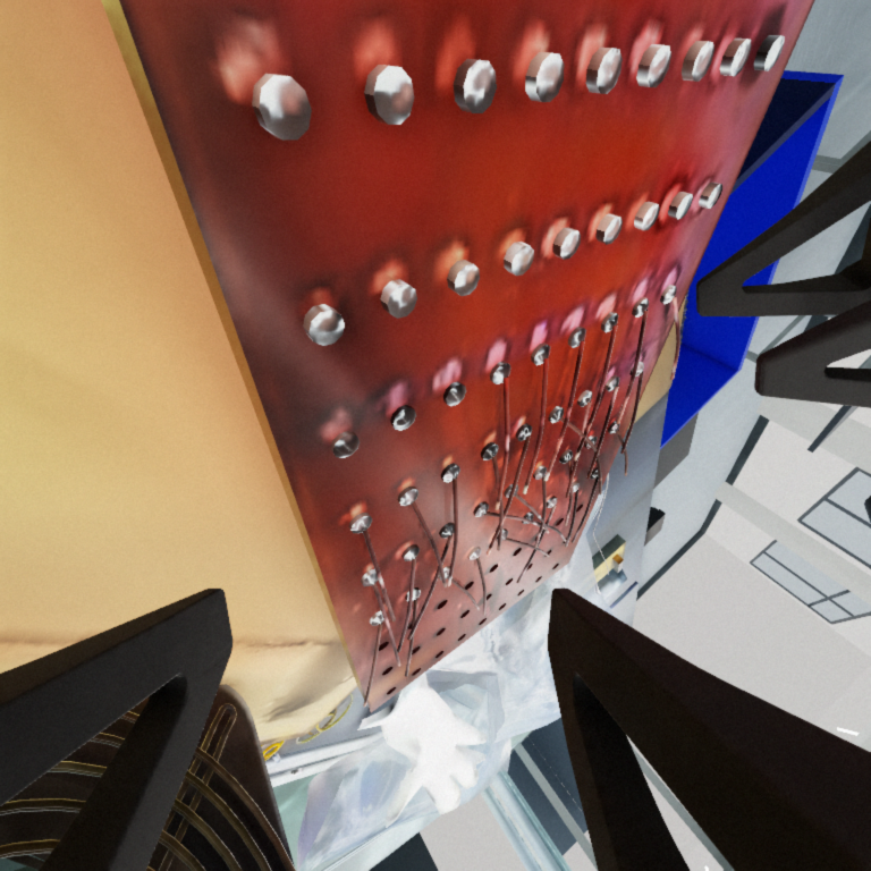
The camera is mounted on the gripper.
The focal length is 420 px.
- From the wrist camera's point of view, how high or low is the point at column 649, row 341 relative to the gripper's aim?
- up 0.045 metres
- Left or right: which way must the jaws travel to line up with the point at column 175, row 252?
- left
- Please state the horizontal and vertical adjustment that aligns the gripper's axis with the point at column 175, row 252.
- left 0.046 metres; up 0.068 metres
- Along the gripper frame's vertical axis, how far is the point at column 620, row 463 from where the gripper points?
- down 0.083 metres
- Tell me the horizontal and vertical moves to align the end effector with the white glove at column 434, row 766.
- right 0.008 metres; down 0.360 metres
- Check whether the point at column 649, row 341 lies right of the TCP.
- yes
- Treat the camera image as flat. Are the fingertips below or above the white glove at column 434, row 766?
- above
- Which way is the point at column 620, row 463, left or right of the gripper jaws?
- right
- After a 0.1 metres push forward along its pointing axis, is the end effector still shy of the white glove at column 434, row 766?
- yes
